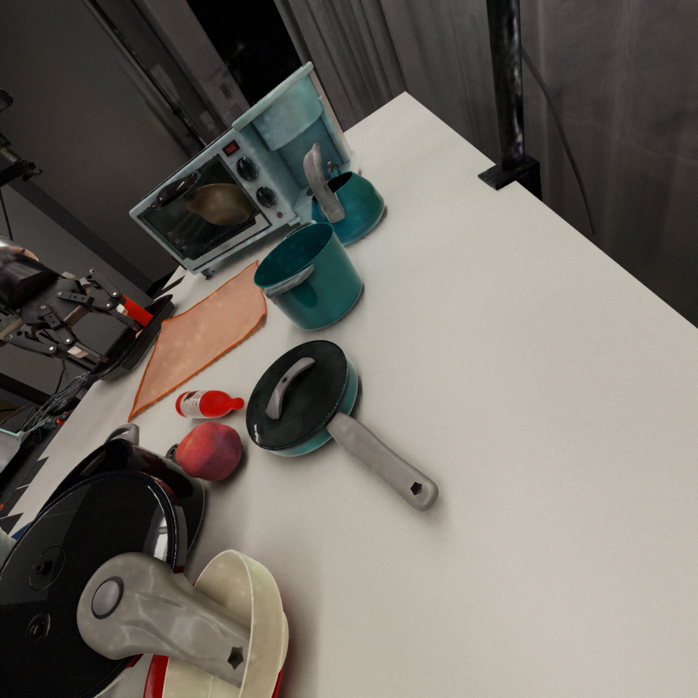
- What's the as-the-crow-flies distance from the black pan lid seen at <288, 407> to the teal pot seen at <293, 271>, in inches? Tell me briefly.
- Roughly 8.7 inches.
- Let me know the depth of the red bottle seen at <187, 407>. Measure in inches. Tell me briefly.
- Around 13.9 inches.
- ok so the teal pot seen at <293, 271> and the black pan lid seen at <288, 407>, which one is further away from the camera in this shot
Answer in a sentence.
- That would be the teal pot.
